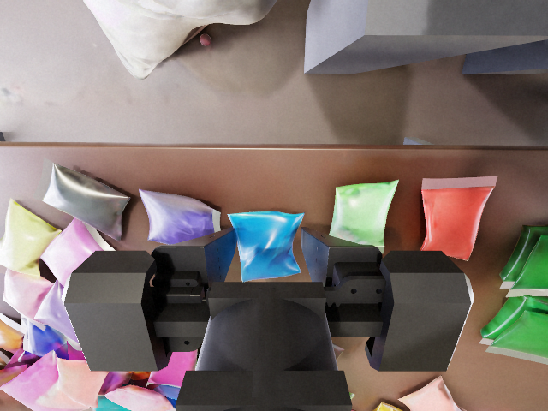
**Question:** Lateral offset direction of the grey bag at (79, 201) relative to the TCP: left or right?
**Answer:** Going by the photo, left.

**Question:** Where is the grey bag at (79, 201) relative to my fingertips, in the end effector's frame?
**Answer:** Go 15.6 centimetres left, 1.9 centimetres up and 1.5 centimetres forward.

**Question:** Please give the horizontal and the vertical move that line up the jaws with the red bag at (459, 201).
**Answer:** 15.5 centimetres right and 1.9 centimetres up, roughly.

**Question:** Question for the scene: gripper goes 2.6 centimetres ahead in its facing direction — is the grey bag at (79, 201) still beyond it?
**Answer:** no

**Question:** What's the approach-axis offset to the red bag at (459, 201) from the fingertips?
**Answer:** I'd say 1.6 centimetres.

